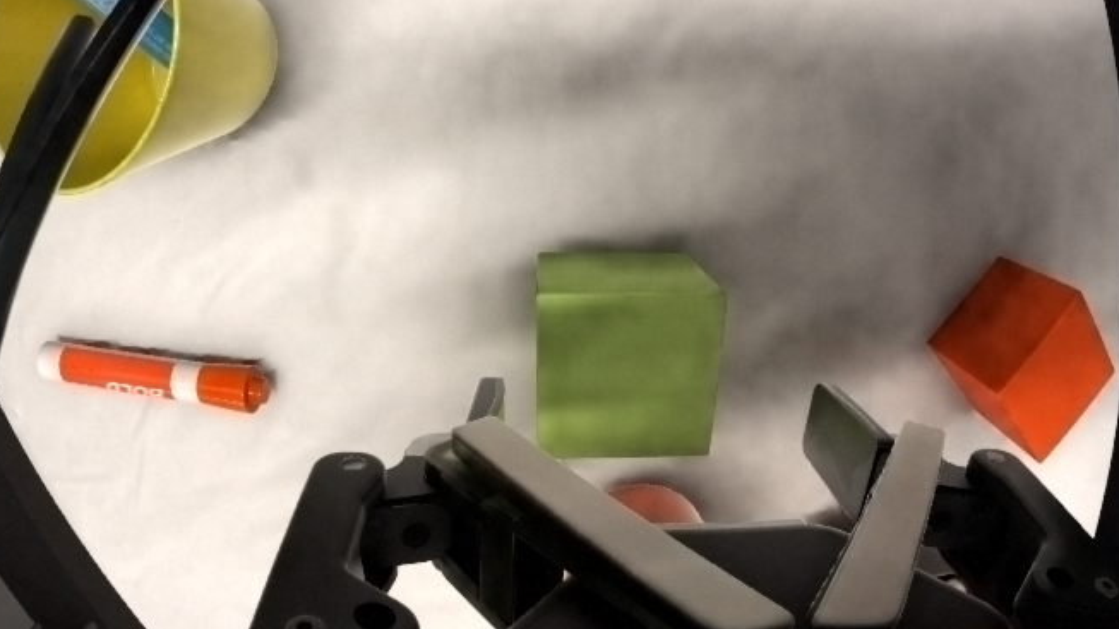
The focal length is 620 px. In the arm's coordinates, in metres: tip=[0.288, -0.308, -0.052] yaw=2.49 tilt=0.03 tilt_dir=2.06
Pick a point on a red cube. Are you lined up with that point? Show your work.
Red cube: pixel (1034, 328)
Spot straight below the gripper: (654, 386)
Gap right in the image ≈ 0.150 m
Gap up in the image ≈ 0.019 m
Image right, in the arm's axes = (cos(yaw), sin(yaw)) = (cos(2.49), sin(2.49)) = (-0.795, 0.606)
Image up, in the arm's axes = (-sin(yaw), cos(yaw)) = (-0.606, -0.795)
Move = gap right * image right + gap up * image up = 0.150 * (-0.795, 0.606) + 0.019 * (-0.606, -0.795) = (-0.131, 0.076) m
New position = tip + move = (0.288, -0.308) + (-0.131, 0.076) = (0.157, -0.232) m
Distance to move = sqrt((-0.131)^2 + 0.076^2) = 0.151 m
Lined up (within 0.02 m)? 0.151 >= 0.02, so no
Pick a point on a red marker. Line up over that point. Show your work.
Red marker: pixel (172, 371)
Spot straight below the gripper: (654, 386)
Gap right in the image ≈ -0.181 m
Gap up in the image ≈ -0.017 m, after correcting for the viewing angle (in raw pixels, the point is above the landing spot)
Image right, in the arm's axes = (cos(yaw), sin(yaw)) = (cos(2.49), sin(2.49)) = (-0.795, 0.606)
Image up, in the arm's axes = (-sin(yaw), cos(yaw)) = (-0.606, -0.795)
Move = gap right * image right + gap up * image up = -0.181 * (-0.795, 0.606) + (-0.017) * (-0.606, -0.795) = (0.154, -0.096) m
New position = tip + move = (0.288, -0.308) + (0.154, -0.096) = (0.442, -0.404) m
Distance to move = sqrt(0.154^2 + (-0.096)^2) = 0.181 m
Lined up already (within 0.02 m)? 0.181 >= 0.02, so no
